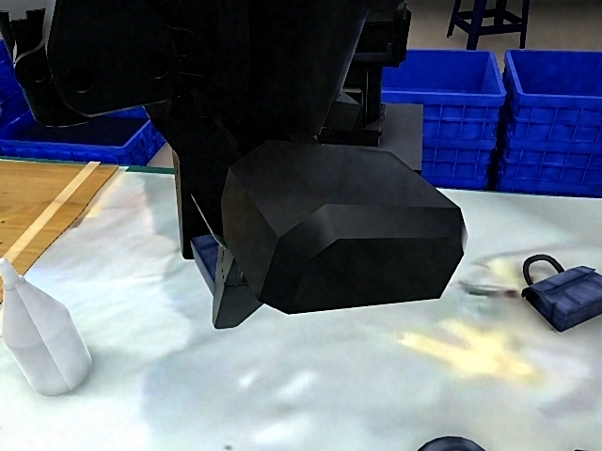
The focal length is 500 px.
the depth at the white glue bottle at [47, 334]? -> roughly 244 mm
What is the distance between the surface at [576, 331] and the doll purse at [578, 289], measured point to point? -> roughly 24 mm
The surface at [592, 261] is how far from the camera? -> roughly 330 mm
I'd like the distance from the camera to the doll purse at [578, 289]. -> roughly 287 mm
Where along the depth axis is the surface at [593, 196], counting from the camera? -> roughly 1504 mm
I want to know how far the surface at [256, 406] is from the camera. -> roughly 256 mm
